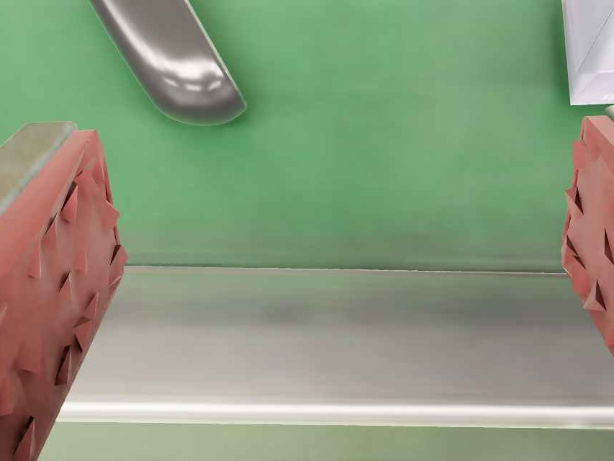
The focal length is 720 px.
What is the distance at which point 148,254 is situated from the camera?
0.20 metres

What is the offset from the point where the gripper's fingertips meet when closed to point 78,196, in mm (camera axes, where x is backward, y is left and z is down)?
(9, 24, 0)

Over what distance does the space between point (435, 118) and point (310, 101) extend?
3.8 cm

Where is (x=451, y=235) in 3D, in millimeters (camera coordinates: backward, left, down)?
(-207, -42, 1)

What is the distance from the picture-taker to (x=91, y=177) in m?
0.07

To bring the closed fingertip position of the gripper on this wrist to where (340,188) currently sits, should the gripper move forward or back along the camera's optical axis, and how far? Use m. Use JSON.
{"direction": "forward", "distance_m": 0.136}

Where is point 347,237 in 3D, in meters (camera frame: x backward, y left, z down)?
(-0.207, -0.012, 0.002)

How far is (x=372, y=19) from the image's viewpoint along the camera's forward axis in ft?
0.73

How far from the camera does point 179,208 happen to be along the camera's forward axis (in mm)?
208

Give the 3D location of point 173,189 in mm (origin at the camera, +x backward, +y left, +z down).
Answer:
(-209, 39, -12)

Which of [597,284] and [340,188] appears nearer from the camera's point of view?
[597,284]

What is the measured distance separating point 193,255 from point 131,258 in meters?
0.02

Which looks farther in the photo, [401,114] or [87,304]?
[401,114]

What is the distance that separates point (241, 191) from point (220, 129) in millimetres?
20

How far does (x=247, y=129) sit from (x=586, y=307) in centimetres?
15.8

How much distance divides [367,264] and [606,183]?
5.66 inches

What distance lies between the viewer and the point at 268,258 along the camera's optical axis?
8.08 inches

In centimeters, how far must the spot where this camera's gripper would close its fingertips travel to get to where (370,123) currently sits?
14.4

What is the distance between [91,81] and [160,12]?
0.04 meters

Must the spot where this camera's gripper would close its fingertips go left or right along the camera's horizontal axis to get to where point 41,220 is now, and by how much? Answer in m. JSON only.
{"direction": "left", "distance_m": 0.024}

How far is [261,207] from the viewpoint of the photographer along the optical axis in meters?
0.21

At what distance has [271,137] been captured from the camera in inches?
8.38

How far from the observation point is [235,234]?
20.6 cm

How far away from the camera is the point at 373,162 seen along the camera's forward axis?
21.1 centimetres
